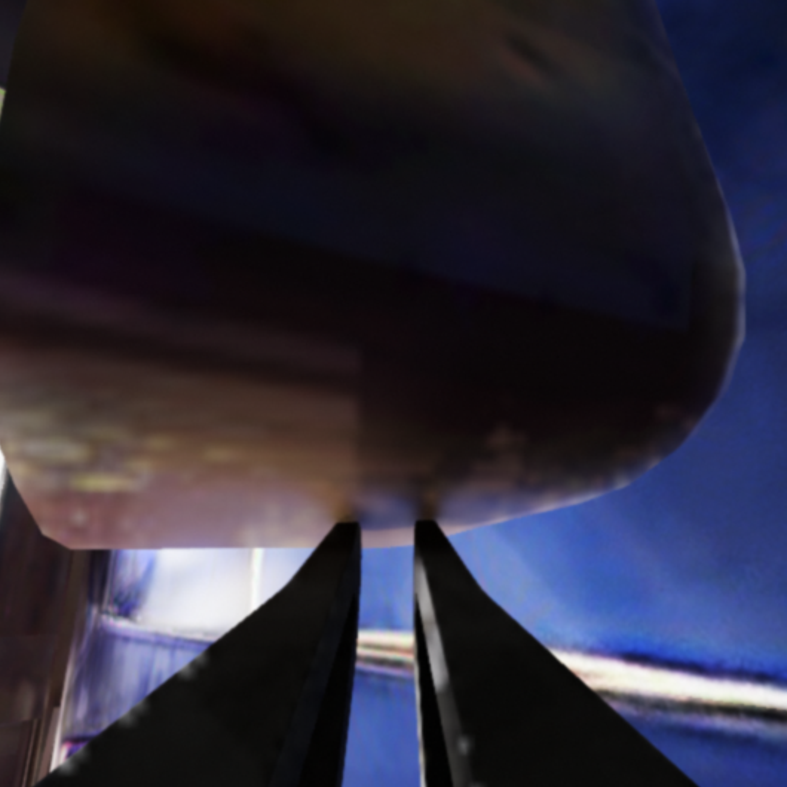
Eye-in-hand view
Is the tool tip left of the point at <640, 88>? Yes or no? yes
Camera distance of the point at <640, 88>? approx. 3.4 in
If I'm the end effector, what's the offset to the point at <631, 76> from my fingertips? right by 1.5 in; up by 3.2 in; forward by 0.4 in
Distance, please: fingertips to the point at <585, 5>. approx. 3.9 in
